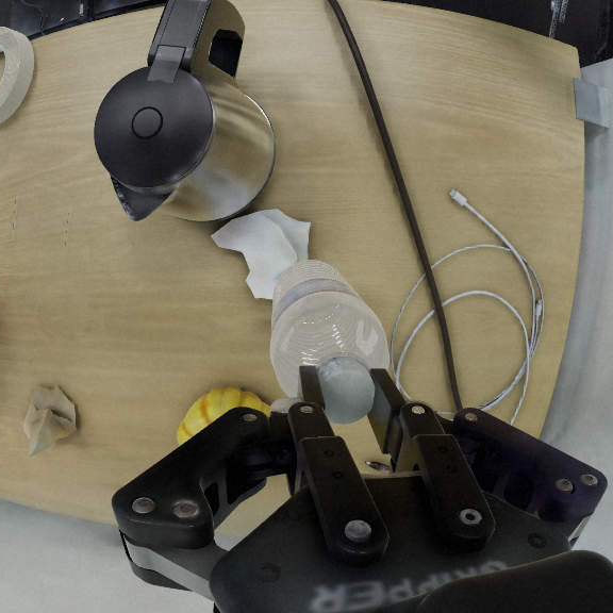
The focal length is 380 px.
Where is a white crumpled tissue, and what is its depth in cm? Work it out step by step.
Location: (268, 249)
Edges: (247, 262), (304, 221)
Size in pixels = sqrt((304 - 247)^2 + (262 - 221)^2) = 70 px
Physical size: about 7.4 cm
Depth = focal length * physical size / size in pixels = 380 * 7.4 / 70 = 40.2 cm
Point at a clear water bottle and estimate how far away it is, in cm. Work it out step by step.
Location: (319, 318)
Edges: (271, 336), (370, 308)
Size in pixels = sqrt((370 - 271)^2 + (336 - 308)^2) = 103 px
Physical size: about 5.4 cm
Depth = focal length * physical size / size in pixels = 380 * 5.4 / 103 = 19.9 cm
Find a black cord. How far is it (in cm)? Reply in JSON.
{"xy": [345, 27], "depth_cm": 31.8}
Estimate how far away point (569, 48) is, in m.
0.337
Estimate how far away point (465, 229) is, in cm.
40.7
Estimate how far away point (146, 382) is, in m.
0.450
